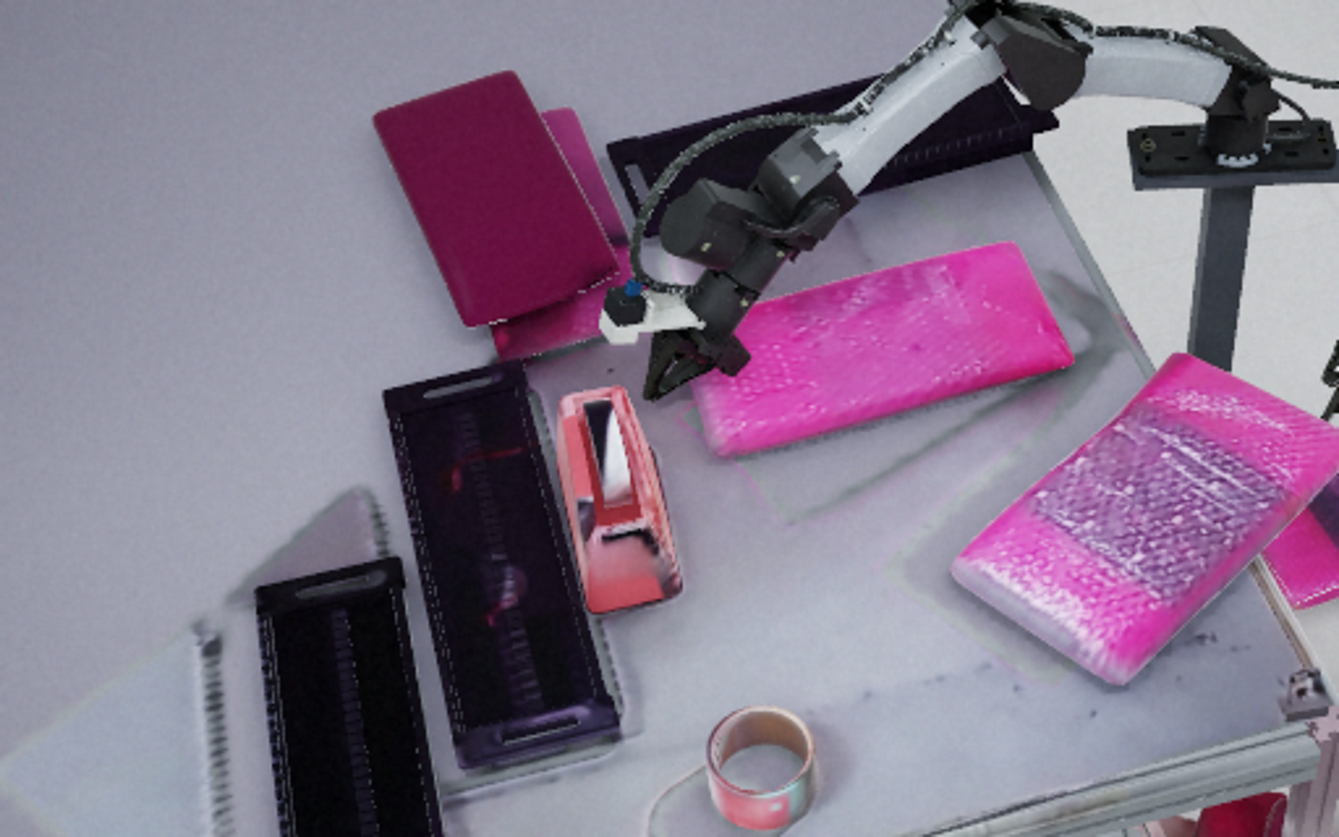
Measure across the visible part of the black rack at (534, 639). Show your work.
Actual span ≈ 13.6 cm
Opposite edges: (421, 580), (566, 544)
Span in the image = sqrt((566 - 421)^2 + (580 - 544)^2) = 149 px
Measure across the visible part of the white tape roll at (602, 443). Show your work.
Actual span ≈ 9.6 cm
Opposite edges: (596, 400), (619, 504)
Span in the image = sqrt((619 - 596)^2 + (504 - 400)^2) = 107 px
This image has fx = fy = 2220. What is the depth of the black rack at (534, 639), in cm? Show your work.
Depth = focal length * actual span / span in the image = 2220 * 13.6 / 149 = 202.6 cm
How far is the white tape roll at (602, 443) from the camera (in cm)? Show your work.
Depth = focal length * actual span / span in the image = 2220 * 9.6 / 107 = 199.2 cm
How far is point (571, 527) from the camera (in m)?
2.06
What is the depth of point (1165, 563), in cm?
192.5
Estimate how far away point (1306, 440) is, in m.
2.02
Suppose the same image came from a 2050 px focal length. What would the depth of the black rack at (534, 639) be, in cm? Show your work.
Depth = focal length * actual span / span in the image = 2050 * 13.6 / 149 = 187.1 cm
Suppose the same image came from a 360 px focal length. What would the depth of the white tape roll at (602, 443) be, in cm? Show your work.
Depth = focal length * actual span / span in the image = 360 * 9.6 / 107 = 32.3 cm
